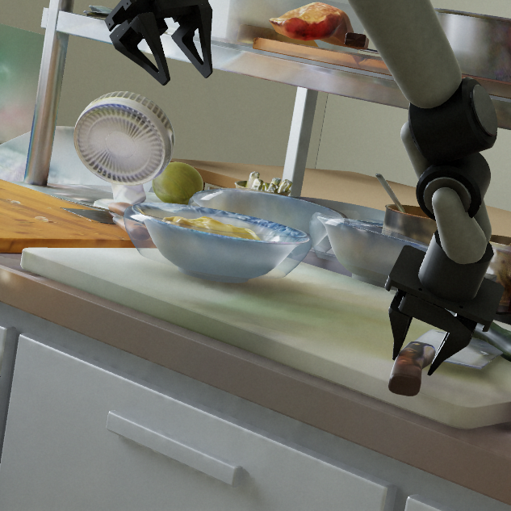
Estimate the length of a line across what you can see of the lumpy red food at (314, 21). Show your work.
Actual span ≈ 10.6 cm
Edge pixels: (280, 16), (352, 27)
Apparent span = √((352 − 280)² + (27 − 16)²) = 73 px
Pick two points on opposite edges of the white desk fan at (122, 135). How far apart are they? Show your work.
Actual span ≈ 17.8 cm
Edge pixels: (109, 93), (144, 200)
Apparent span = √((144 − 109)² + (200 − 93)²) = 113 px
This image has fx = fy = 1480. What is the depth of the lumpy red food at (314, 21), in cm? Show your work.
Depth = focal length × actual span / apparent span = 1480 × 10.6 / 73 = 214.9 cm
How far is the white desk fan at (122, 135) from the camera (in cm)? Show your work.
Depth = focal length × actual span / apparent span = 1480 × 17.8 / 113 = 233.1 cm
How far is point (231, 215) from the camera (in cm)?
184.9
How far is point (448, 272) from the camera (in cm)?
131.3
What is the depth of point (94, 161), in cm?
228.3
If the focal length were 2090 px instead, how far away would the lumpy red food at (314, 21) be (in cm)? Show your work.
Depth = focal length × actual span / apparent span = 2090 × 10.6 / 73 = 303.5 cm
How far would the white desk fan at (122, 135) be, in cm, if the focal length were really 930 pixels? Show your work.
Depth = focal length × actual span / apparent span = 930 × 17.8 / 113 = 146.5 cm
